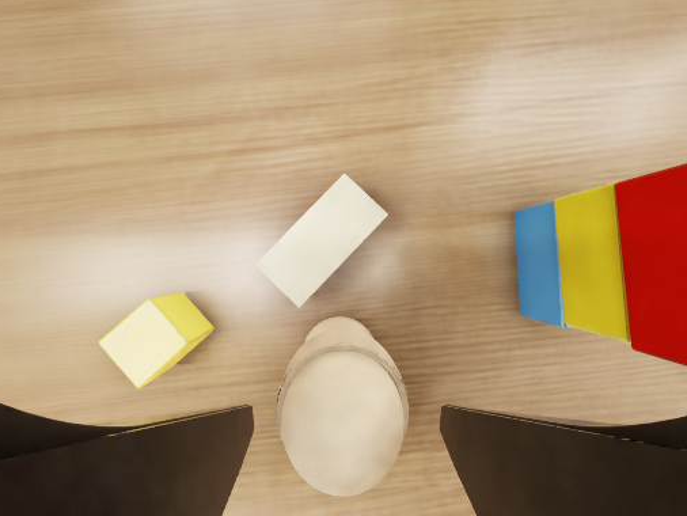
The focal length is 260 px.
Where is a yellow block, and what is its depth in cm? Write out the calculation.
Position in the image: (598, 257)
Edge pixels: (585, 190), (597, 333)
Span in the image = √((597 - 585)² + (333 - 190)²) = 144 px
Physical span ≈ 5.9 cm
Depth = focal length · physical span / span in the image = 260 · 5.9 / 144 = 10.7 cm
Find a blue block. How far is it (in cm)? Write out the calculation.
Position in the image: (531, 283)
Edge pixels: (530, 206), (547, 324)
Span in the image = √((547 - 530)² + (324 - 206)²) = 119 px
Physical span ≈ 6.2 cm
Depth = focal length · physical span / span in the image = 260 · 6.2 / 119 = 13.5 cm
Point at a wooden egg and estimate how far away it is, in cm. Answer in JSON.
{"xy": [331, 418], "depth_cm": 7.3}
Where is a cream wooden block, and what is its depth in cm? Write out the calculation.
Position in the image: (298, 274)
Edge pixels: (277, 286), (366, 193)
Span in the image = √((366 - 277)² + (286 - 193)²) = 129 px
Physical span ≈ 6.1 cm
Depth = focal length · physical span / span in the image = 260 · 6.1 / 129 = 12.3 cm
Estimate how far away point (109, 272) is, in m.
0.15
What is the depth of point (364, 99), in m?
0.16
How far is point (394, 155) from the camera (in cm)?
15.6
